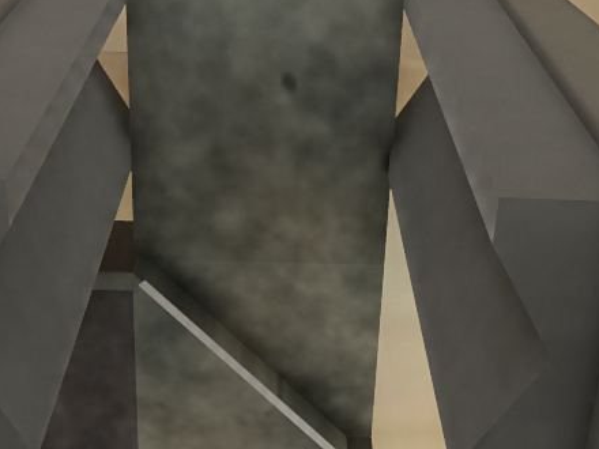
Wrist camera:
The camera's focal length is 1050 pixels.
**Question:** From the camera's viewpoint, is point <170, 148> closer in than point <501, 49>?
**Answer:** no

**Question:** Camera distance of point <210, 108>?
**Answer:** 10.8 cm

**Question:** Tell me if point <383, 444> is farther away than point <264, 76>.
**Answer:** yes

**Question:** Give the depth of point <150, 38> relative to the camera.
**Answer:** 10.5 cm

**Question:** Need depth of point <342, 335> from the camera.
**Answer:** 12.0 cm

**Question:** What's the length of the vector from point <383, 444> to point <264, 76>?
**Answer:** 11.5 cm

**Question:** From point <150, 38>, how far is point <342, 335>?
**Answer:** 4.0 cm

